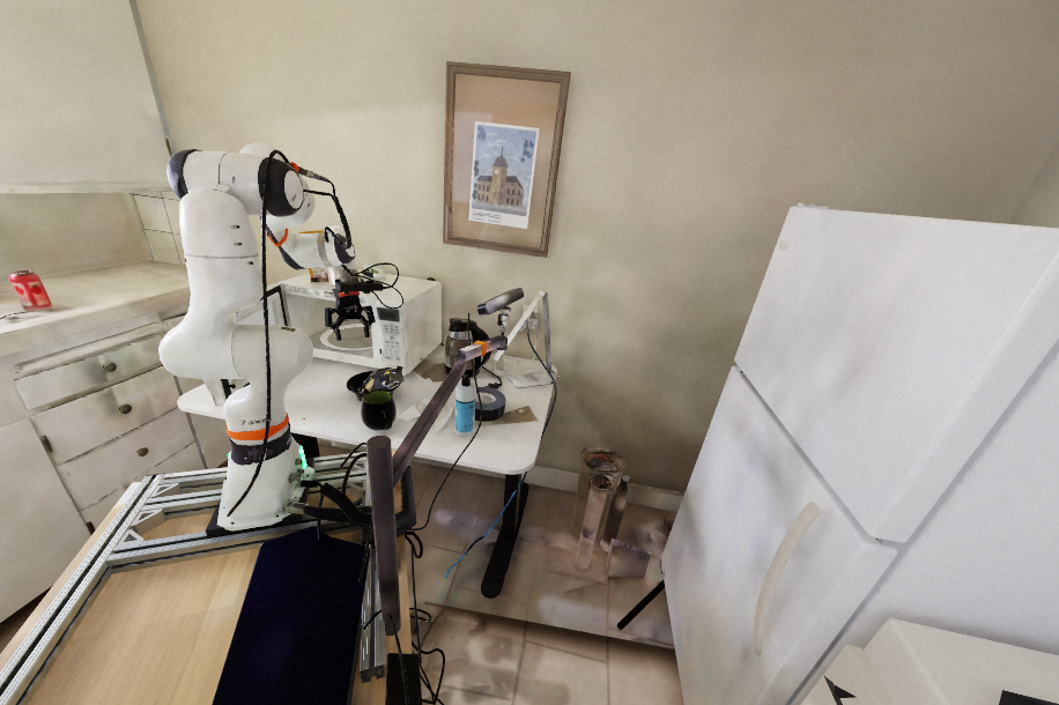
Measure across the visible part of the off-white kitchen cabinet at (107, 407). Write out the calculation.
True size ~ 18.8 cm
Endpoints: (99, 390), (120, 434)
Size in the image = sqrt((120 - 99)**2 + (434 - 390)**2) = 49 px
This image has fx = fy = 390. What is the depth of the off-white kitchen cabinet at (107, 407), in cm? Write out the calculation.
Distance = focal length * true size / size in the image = 390 * 18.8 / 49 = 149.6 cm
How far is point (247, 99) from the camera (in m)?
1.582
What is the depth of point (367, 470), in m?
1.017
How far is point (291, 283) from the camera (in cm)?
150.1
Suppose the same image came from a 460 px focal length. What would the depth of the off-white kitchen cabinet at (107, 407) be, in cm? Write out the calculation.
Distance = focal length * true size / size in the image = 460 * 18.8 / 49 = 176.5 cm
